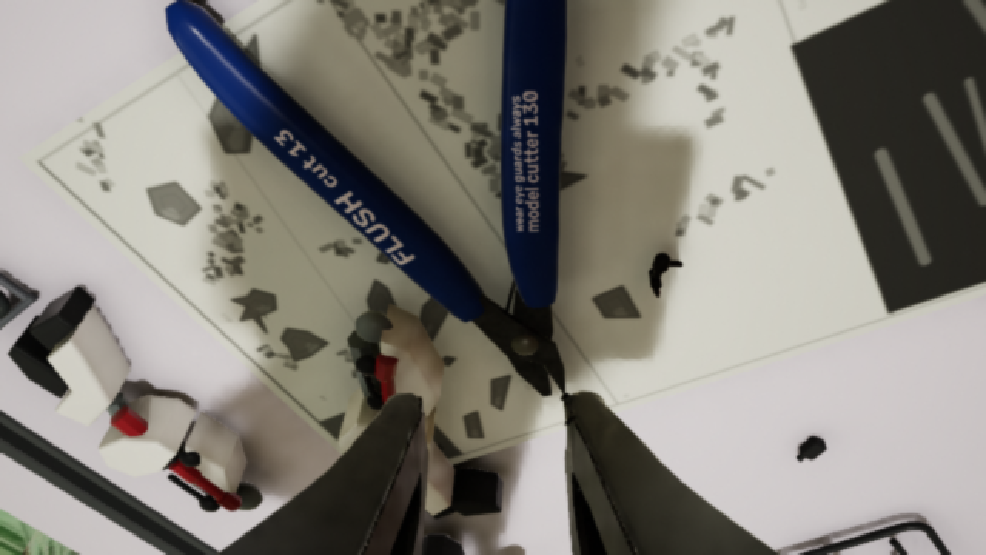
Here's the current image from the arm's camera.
Give the two-axis move, ignoring depth, that centers the gripper on the blue nippers. Reply in plain English.
Adjust 0.6 cm right and 5.3 cm up.
Can you tell me the distance from the gripper's fingers to point x=868, y=316? Reply in plain English.
It's 11.8 cm.
Along the line the hand is pointing, how far ahead of the fingertips does the blue nippers lie? Reply in plain English.
The blue nippers is 5.1 cm ahead.
Going 5.5 cm along the direction the fingers point: short of the black runner at x=848, y=544 still? True or false?
True
Where does the black runner at x=848, y=544 lie vertically with respect to the gripper's line of approach, according to the wrist camera? Reply in plain English.
12.0 cm down in the wrist view.
Distance and direction, both horizontal and vertical, from the gripper's aim to point x=8, y=82? Reply in plain English.
You'd go 10.9 cm left and 3.6 cm up.
